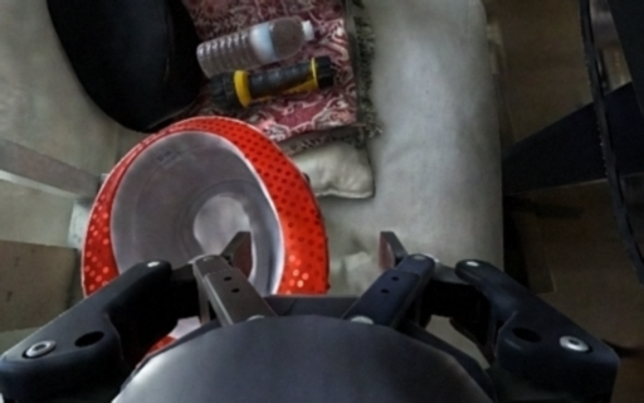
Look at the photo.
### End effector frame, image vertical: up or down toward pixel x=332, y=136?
up

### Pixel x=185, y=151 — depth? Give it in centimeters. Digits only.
33.4

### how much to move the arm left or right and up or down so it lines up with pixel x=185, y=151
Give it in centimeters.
left 13.8, then up 3.9

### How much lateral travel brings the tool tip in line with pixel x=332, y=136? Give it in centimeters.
right 2.1

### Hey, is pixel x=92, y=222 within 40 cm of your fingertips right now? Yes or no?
yes

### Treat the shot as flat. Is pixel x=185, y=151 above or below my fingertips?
above

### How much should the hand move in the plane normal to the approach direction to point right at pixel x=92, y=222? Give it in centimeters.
left 21.0, then down 2.2

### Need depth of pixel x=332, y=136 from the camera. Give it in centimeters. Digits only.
54.1

